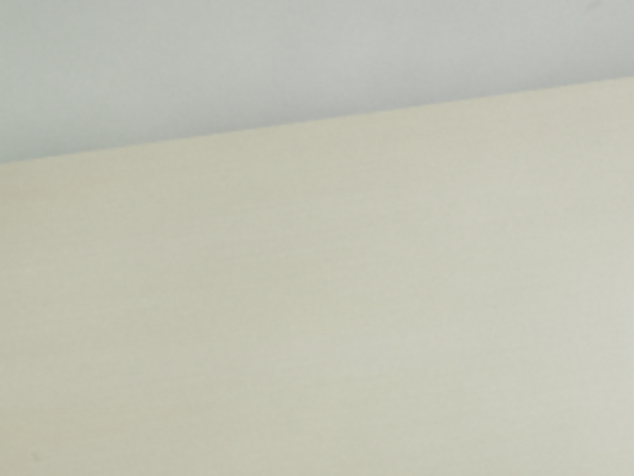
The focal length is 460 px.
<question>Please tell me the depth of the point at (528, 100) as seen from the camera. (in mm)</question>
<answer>Looks like 256 mm.</answer>
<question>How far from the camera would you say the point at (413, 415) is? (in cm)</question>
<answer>19.2 cm, roughly.</answer>
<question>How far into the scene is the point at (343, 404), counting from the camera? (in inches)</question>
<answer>It's roughly 7.5 in from the lens.</answer>
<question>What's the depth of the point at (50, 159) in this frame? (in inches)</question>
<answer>Somewhere near 8.7 in.</answer>
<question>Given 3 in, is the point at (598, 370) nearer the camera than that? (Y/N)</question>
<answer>N</answer>
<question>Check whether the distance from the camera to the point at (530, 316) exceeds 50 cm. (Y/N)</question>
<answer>N</answer>
